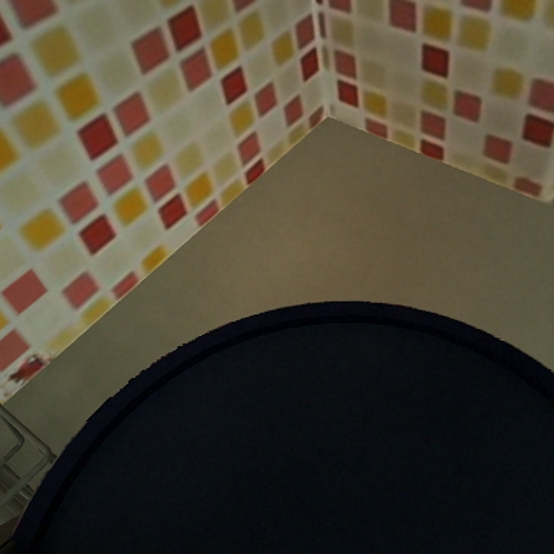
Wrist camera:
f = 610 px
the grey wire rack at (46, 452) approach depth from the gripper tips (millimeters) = 121
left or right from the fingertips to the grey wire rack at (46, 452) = left
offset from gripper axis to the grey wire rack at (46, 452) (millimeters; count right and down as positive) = -120, 84
